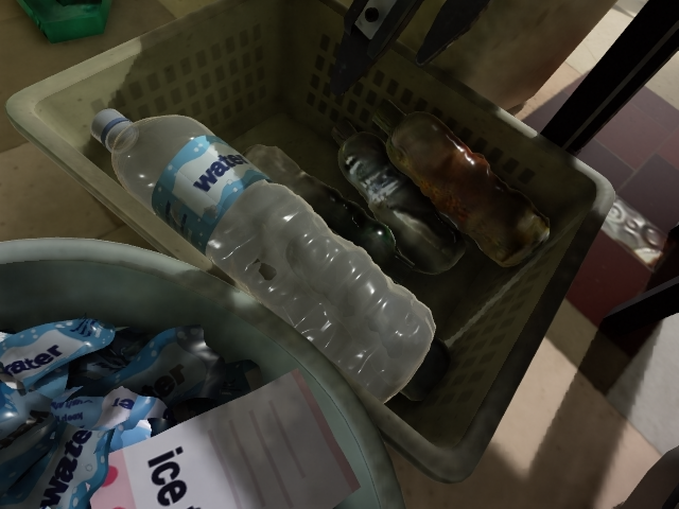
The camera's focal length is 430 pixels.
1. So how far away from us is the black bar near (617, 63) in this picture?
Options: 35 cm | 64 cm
35 cm
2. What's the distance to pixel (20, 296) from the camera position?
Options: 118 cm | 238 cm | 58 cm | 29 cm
29 cm
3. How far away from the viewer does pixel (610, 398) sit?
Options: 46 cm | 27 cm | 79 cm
46 cm
